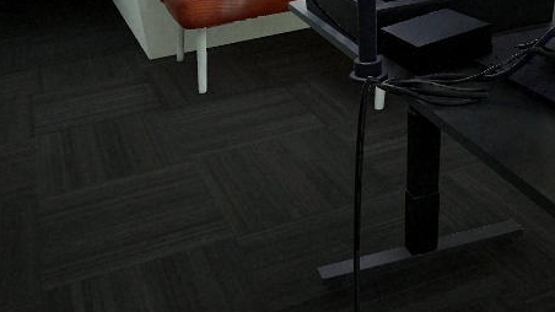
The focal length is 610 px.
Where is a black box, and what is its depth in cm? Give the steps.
Pixel: (446, 41)
Opposite edges: (385, 57), (490, 25)
Span in the image = sqrt((490 - 385)^2 + (57 - 25)^2) = 110 px
Physical span ≈ 17.3 cm
Depth = focal length * physical span / span in the image = 610 * 17.3 / 110 = 95.9 cm
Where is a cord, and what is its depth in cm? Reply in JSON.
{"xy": [451, 103], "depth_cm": 82.6}
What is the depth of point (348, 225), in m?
1.993
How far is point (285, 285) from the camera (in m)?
1.760
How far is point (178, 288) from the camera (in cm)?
179.4
